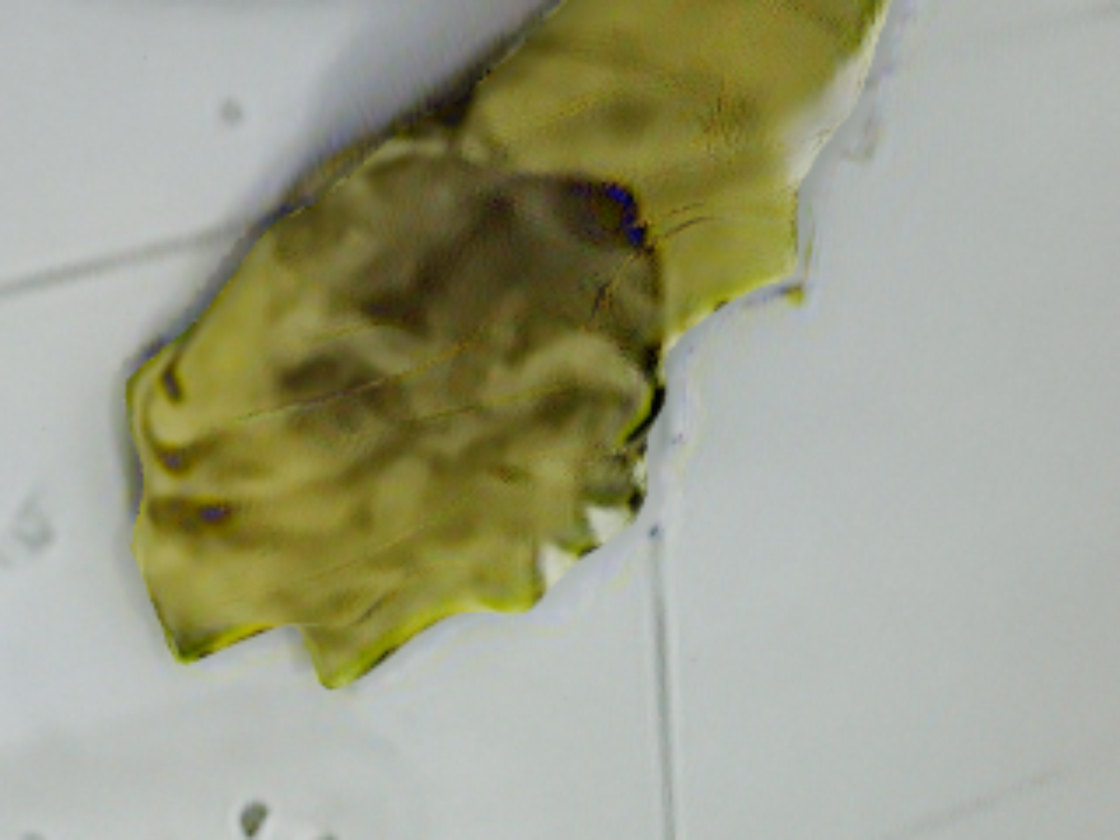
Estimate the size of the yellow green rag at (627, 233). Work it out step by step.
Real size ≈ 30.4 cm
Edge pixels: (158, 615), (881, 27)
Apparent size = √((881 − 158)² + (615 − 27)²) = 932 px
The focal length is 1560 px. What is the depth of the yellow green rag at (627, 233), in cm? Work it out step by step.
Distance = focal length × real size / apparent size = 1560 × 30.4 / 932 = 50.9 cm
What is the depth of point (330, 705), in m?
0.58
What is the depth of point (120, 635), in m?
0.53
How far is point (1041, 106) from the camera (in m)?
0.57
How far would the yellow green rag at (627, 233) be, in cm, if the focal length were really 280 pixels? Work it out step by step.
Distance = focal length × real size / apparent size = 280 × 30.4 / 932 = 9.1 cm
